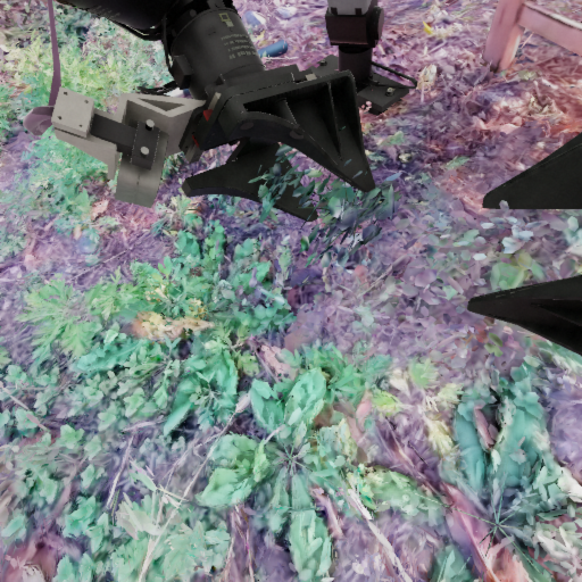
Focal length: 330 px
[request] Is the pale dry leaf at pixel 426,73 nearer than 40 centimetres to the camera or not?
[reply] nope
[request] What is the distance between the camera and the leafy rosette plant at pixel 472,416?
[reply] 33.3 centimetres
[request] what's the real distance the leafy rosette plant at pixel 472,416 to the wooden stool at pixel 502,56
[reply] 62.7 centimetres
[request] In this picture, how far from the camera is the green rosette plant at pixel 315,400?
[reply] 32.9 centimetres
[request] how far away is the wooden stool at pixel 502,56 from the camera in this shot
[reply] 57.7 centimetres
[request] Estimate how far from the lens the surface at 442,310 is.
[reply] 39.2 centimetres
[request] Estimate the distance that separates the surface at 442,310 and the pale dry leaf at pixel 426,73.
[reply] 50.5 centimetres
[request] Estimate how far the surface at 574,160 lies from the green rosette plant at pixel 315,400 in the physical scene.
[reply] 27.4 centimetres
